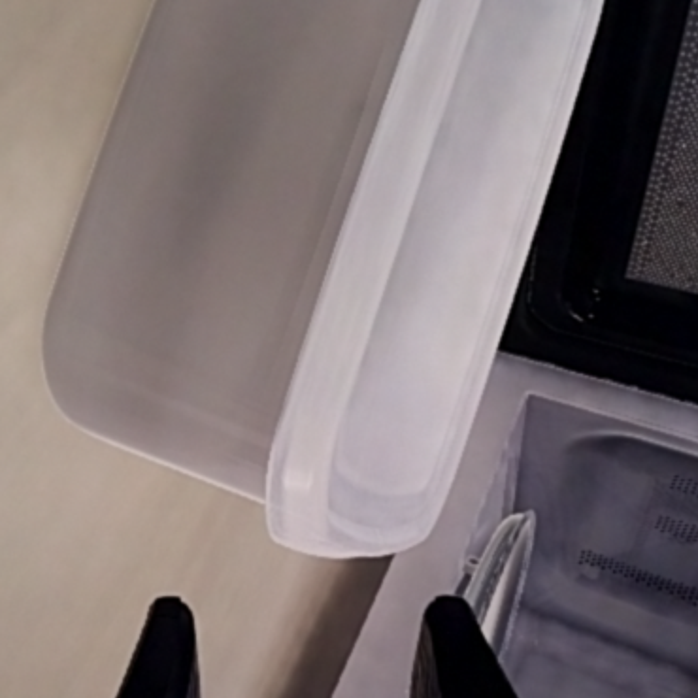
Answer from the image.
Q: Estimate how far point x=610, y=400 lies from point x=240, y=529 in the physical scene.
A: roughly 9.8 in
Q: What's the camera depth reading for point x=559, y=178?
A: Approximately 15.0 in.
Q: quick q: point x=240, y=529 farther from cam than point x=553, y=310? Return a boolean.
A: false
